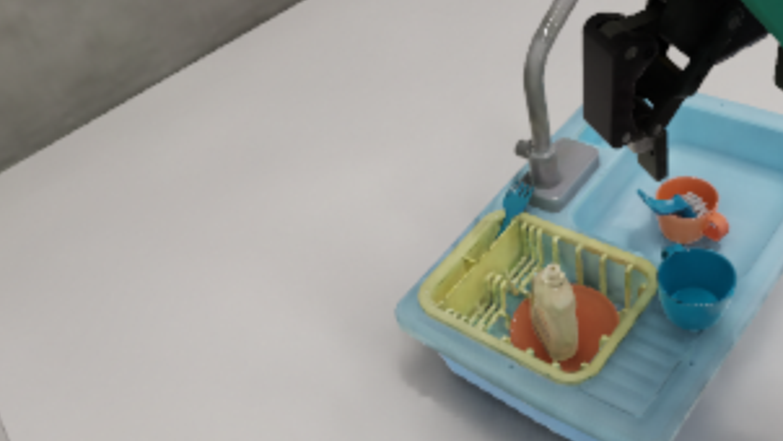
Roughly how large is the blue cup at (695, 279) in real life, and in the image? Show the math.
Real size: about 6.5 cm
Edges: (687, 329), (701, 249)
Size in pixels = sqrt((701 - 687)^2 + (329 - 249)^2) = 81 px
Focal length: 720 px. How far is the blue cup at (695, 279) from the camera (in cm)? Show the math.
Distance from the camera = focal length * real size / size in pixels = 720 * 6.5 / 81 = 57.8 cm
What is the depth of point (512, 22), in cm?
107.6
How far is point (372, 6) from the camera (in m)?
1.184
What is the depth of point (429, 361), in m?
0.728
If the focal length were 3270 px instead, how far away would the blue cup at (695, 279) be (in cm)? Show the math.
Distance from the camera = focal length * real size / size in pixels = 3270 * 6.5 / 81 = 262.4 cm
